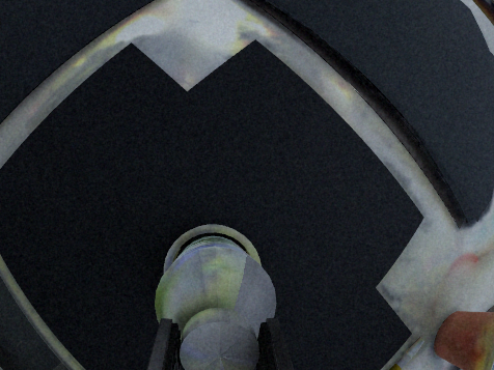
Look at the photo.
- What is the lateral distance, with direction, from the gripper tips to the orange cup at (458,321)?
- right by 37.5 centimeters
- what is distance of the orange cup at (458,321) to the camera
- 22.0 centimeters
